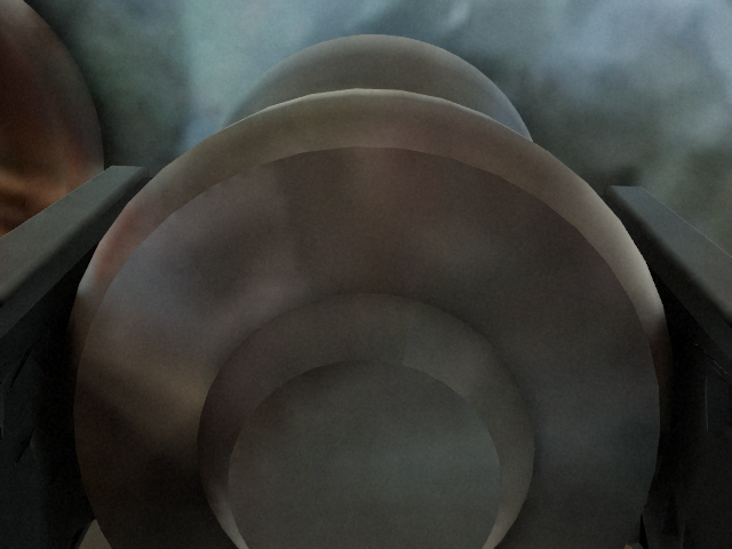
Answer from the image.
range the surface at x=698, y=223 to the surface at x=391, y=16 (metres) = 0.07
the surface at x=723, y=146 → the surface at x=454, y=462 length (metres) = 0.13
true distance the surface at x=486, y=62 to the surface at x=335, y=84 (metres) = 0.06
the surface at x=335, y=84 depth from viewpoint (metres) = 0.10
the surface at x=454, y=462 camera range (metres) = 0.05
